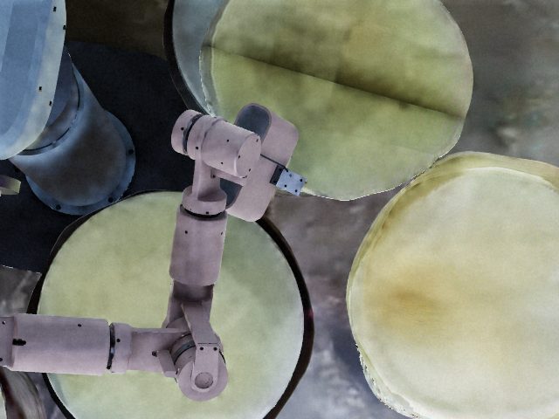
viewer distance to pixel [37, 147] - 11ft
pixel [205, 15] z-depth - 11ft
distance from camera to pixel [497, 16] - 13ft
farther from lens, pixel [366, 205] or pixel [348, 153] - pixel [366, 205]
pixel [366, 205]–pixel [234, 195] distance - 4ft
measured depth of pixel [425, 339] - 10ft
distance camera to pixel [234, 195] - 9ft
